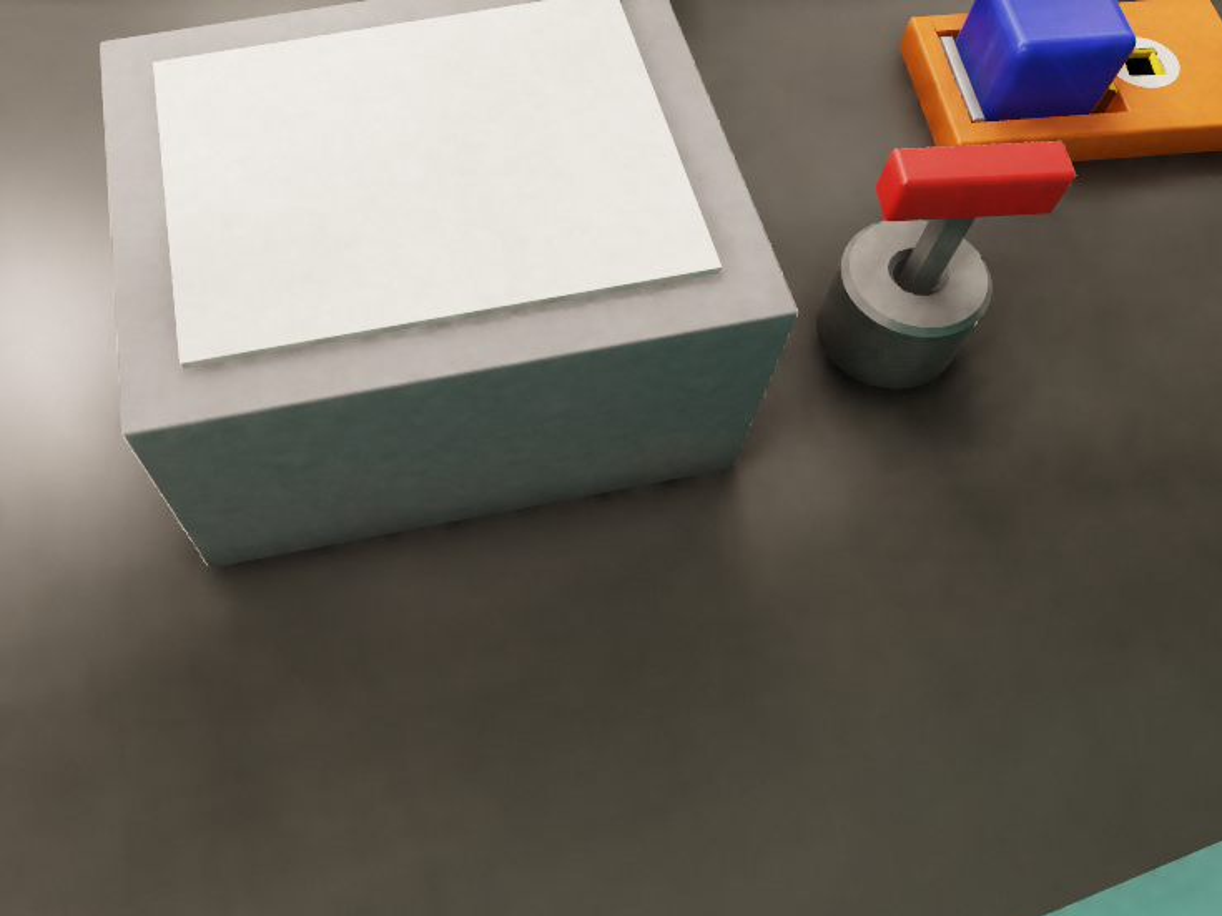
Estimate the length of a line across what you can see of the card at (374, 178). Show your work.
True size ≈ 13.0 cm
Edge pixels: (166, 215), (668, 127)
Apparent size = √((668 - 166)² + (215 - 127)²) = 510 px
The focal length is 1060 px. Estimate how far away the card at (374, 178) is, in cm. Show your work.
Depth = focal length × true size / apparent size = 1060 × 13.0 / 510 = 27.0 cm
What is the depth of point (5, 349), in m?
0.347
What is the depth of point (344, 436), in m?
0.258
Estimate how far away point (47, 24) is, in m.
0.417
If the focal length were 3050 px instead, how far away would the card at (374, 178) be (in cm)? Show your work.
Depth = focal length × true size / apparent size = 3050 × 13.0 / 510 = 77.7 cm
